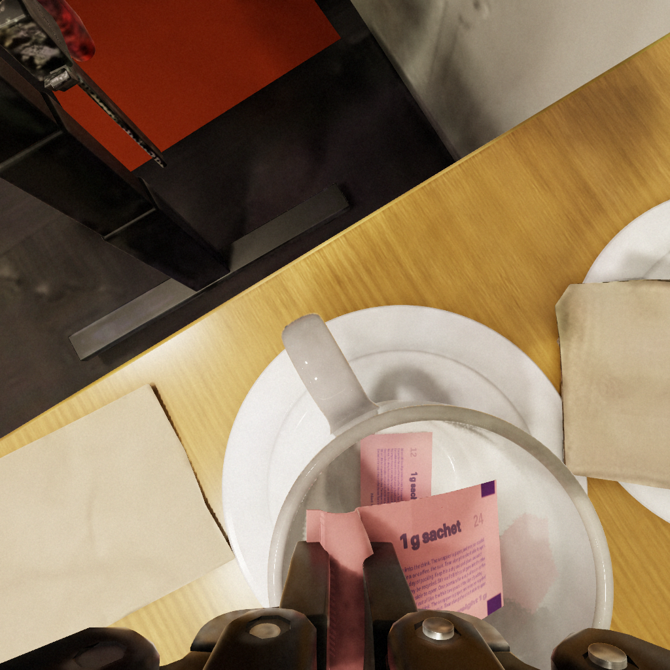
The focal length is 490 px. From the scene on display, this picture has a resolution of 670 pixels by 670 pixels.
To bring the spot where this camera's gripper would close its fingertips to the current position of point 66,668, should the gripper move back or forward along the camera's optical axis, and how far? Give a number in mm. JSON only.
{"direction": "back", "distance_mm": 52}

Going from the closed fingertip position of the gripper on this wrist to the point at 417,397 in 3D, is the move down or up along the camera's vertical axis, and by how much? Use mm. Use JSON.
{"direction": "up", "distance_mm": 21}

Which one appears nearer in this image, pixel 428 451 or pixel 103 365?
pixel 428 451

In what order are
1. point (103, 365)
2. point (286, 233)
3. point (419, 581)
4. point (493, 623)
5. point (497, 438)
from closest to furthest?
point (419, 581) < point (497, 438) < point (493, 623) < point (286, 233) < point (103, 365)

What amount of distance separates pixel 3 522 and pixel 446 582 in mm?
252

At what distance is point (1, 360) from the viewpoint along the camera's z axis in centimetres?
106.7

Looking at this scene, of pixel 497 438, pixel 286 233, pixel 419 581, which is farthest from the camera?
pixel 286 233

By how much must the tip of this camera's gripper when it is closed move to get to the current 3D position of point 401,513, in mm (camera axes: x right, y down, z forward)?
(13, -13, 7)

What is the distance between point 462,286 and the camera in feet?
0.88

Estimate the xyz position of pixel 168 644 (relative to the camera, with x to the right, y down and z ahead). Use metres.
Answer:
(-0.086, 0.160, 0.255)

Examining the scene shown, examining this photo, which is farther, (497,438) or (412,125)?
(412,125)

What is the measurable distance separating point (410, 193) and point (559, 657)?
0.811 ft

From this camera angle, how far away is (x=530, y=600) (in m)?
0.16

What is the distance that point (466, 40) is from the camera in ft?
2.60

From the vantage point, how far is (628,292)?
252 millimetres

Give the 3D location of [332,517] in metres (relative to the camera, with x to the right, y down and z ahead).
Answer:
(0.000, 0.037, 0.100)

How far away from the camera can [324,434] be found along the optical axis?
0.827 feet

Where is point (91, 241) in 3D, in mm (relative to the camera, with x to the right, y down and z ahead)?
(-534, -206, 1085)

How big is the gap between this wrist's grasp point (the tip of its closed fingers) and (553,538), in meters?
0.08

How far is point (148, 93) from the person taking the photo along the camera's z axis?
43.78 inches

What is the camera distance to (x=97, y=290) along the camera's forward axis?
107.4 centimetres

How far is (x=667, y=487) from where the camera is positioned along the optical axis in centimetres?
24.7

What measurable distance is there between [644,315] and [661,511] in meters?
0.10

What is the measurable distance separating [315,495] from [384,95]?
3.525 ft

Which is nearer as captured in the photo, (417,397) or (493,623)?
(493,623)

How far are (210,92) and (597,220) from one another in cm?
105.4

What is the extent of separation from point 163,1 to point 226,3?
14.4cm
